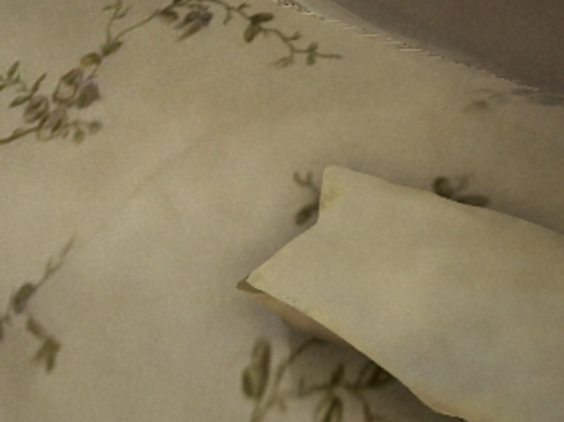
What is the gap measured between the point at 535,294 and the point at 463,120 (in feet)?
0.209

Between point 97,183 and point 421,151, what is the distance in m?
0.080

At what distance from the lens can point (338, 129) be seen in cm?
19.5

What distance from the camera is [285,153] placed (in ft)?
0.631

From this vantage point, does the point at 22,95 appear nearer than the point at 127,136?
No

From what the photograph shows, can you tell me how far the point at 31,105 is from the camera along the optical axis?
0.780 ft

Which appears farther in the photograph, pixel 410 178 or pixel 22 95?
pixel 22 95

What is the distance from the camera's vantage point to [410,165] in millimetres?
184

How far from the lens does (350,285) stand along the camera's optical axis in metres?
0.148

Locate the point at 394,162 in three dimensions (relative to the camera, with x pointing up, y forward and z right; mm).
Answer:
(11, 185, 25)

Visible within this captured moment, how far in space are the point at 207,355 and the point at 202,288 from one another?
1.4 centimetres

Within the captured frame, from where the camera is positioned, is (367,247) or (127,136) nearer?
(367,247)

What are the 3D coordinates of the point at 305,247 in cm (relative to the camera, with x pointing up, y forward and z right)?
(-0.7, 15.7, 0.4)

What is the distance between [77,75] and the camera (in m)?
0.237

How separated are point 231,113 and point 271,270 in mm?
64

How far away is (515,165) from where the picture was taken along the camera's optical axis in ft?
0.601

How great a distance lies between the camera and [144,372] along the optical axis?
0.581ft
